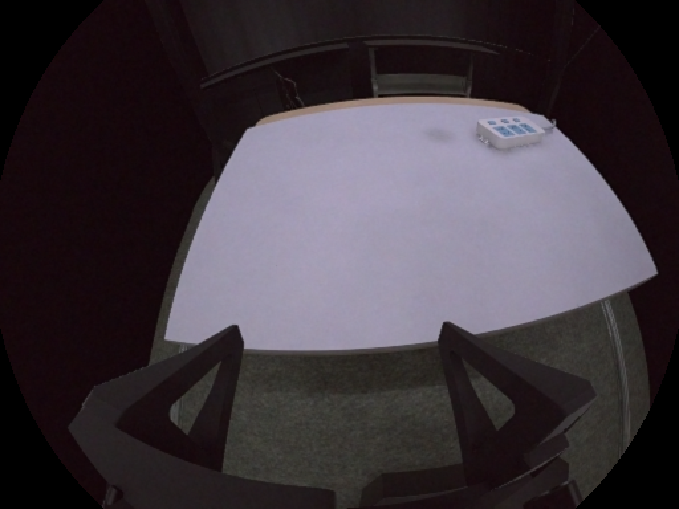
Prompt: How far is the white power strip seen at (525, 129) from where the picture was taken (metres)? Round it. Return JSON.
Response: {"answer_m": 0.32}

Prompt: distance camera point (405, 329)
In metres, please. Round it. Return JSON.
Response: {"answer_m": 0.21}

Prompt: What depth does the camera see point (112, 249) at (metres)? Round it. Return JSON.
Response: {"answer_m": 0.69}

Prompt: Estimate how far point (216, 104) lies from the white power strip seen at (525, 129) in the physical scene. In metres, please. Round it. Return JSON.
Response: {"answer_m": 1.56}

